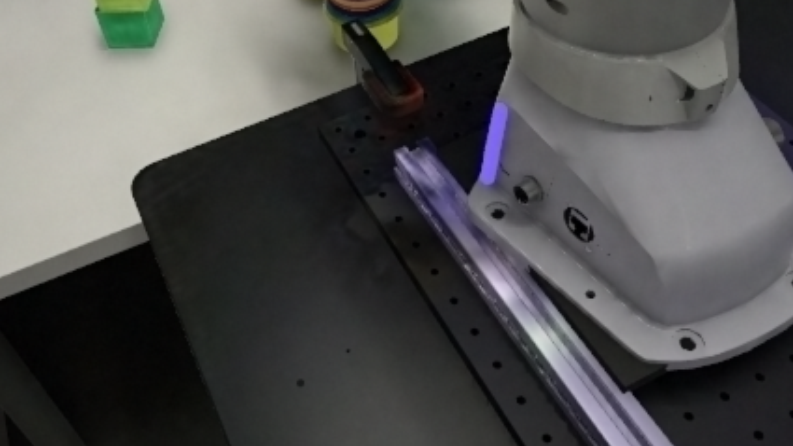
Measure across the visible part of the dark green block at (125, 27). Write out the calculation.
Real size: about 7.2 cm
Edge pixels: (102, 34), (163, 16)
Size in pixels = sqrt((163 - 102)^2 + (34 - 16)^2) = 64 px
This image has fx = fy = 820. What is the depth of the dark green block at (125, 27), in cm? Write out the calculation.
Distance = focal length * real size / size in pixels = 820 * 7.2 / 64 = 92.2 cm
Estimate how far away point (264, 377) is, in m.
0.507
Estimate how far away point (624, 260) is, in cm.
44.8
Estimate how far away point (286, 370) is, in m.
0.509
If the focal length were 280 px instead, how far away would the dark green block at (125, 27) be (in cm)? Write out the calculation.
Distance = focal length * real size / size in pixels = 280 * 7.2 / 64 = 31.5 cm
